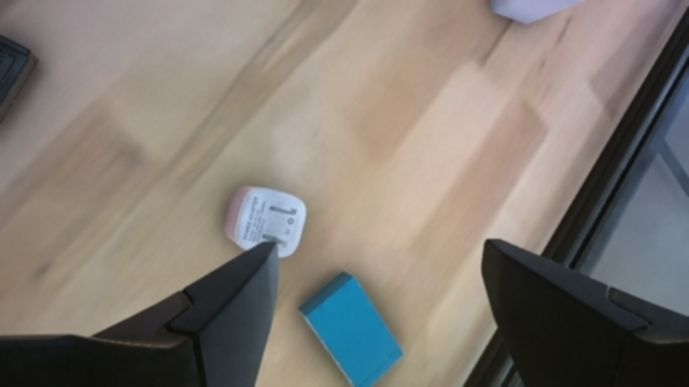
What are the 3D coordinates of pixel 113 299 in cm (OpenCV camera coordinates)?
(-10.5, 4.8, 19.0)

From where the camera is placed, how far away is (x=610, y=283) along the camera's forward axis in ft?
5.619

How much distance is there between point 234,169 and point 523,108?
8.04 inches

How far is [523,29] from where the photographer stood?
0.947 ft

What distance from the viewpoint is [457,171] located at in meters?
0.269

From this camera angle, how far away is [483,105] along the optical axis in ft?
0.906

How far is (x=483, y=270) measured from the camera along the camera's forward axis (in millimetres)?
111

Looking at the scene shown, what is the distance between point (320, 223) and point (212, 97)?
3.39 inches

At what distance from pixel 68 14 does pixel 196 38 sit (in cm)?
5.2

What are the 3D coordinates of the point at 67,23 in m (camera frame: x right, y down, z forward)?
(-0.119, -0.073, 0.179)

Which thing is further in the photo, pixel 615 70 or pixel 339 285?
pixel 615 70

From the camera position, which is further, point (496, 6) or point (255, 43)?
point (496, 6)

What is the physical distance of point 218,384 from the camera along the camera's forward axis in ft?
0.233

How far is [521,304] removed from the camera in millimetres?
89

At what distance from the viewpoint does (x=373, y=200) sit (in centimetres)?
24.4

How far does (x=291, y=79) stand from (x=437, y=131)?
98 millimetres
